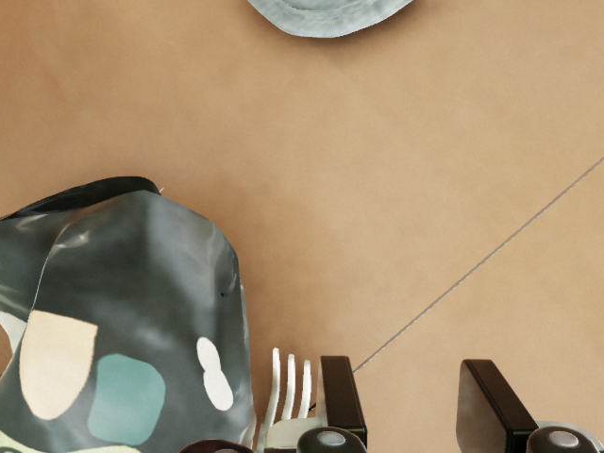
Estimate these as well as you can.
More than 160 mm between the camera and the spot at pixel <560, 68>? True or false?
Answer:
true
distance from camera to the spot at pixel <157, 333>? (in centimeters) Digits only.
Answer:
20.2
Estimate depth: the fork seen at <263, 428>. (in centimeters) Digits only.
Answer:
25.6
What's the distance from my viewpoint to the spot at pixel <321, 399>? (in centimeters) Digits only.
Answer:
15.3
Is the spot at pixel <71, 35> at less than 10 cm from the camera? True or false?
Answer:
false
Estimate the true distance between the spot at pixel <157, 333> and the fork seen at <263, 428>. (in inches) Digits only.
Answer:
2.9
